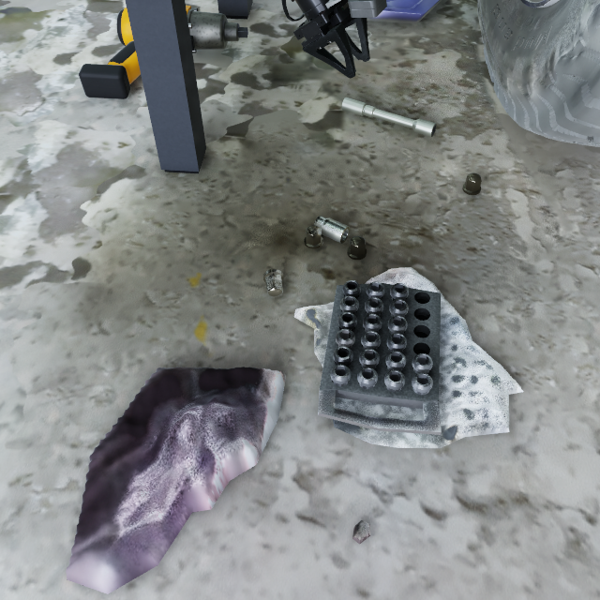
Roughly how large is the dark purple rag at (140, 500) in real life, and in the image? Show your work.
True size: about 25.8 cm
Opposite edges: (78, 583), (243, 366)
Apparent size = sqrt((243 - 78)^2 + (583 - 366)^2) = 273 px
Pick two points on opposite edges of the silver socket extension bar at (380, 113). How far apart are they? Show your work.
True size: about 15.6 cm
Opposite edges: (342, 102), (435, 130)
Apparent size = sqrt((435 - 342)^2 + (130 - 102)^2) = 97 px
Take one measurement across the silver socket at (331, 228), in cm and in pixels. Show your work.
True size: about 4.7 cm
Opposite edges: (315, 221), (347, 236)
Apparent size = sqrt((347 - 315)^2 + (236 - 221)^2) = 35 px
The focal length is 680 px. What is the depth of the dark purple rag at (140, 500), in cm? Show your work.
Distance = focal length * true size / apparent size = 680 * 25.8 / 273 = 64.3 cm
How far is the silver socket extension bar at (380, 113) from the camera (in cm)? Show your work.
Distance = focal length * true size / apparent size = 680 * 15.6 / 97 = 109.4 cm
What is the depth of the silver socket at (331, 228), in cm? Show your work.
Distance = focal length * true size / apparent size = 680 * 4.7 / 35 = 91.3 cm
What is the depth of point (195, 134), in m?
0.947
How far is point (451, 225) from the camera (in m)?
0.912
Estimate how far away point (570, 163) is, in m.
0.993
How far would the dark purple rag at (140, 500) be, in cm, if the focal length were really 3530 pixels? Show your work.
Distance = focal length * true size / apparent size = 3530 * 25.8 / 273 = 333.6 cm
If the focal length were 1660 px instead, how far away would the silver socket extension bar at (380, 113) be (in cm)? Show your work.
Distance = focal length * true size / apparent size = 1660 * 15.6 / 97 = 267.0 cm
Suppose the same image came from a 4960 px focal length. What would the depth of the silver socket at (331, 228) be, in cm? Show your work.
Distance = focal length * true size / apparent size = 4960 * 4.7 / 35 = 666.1 cm
